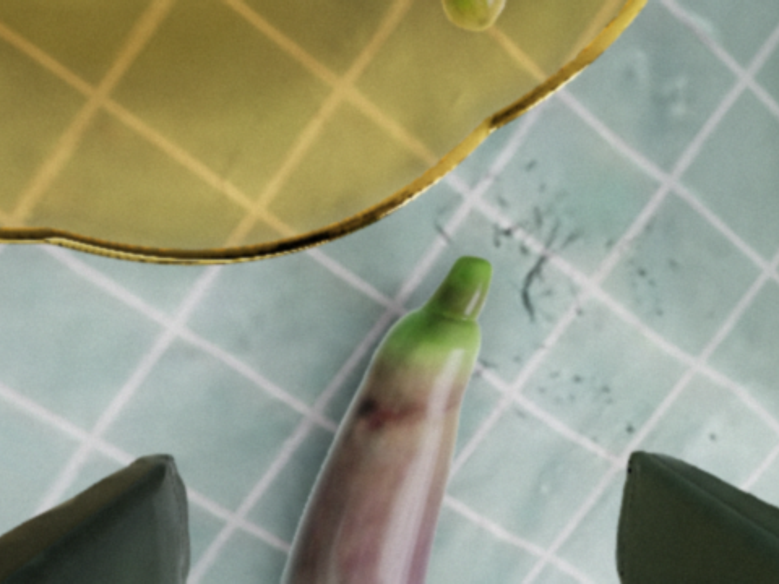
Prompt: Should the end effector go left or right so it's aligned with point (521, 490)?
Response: right

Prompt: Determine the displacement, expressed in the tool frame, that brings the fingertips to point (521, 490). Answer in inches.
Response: 1.6 to the right, 1.9 down, 3.1 forward

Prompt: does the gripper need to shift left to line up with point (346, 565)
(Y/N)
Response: Y

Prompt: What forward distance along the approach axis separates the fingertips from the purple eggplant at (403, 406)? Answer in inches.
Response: 1.6

